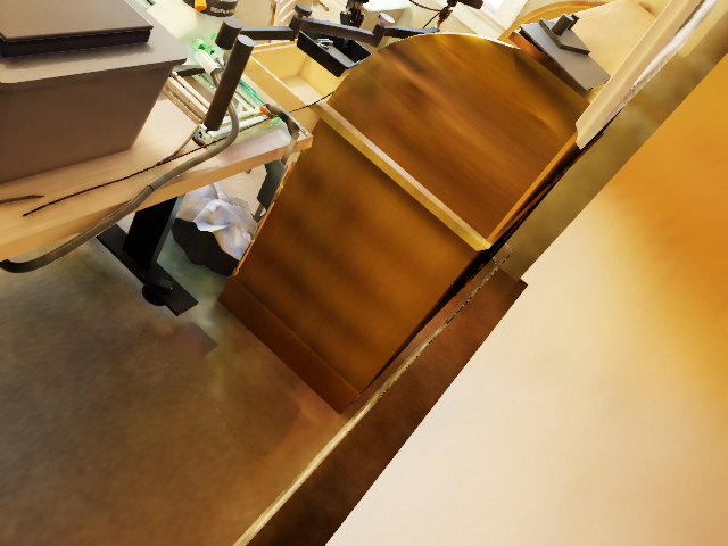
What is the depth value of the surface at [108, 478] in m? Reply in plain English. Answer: 1.62 m from the camera.
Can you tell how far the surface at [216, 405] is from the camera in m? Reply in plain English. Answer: Close to 1.90 m.
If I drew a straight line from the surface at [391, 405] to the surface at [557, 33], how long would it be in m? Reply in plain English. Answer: Close to 1.27 m.
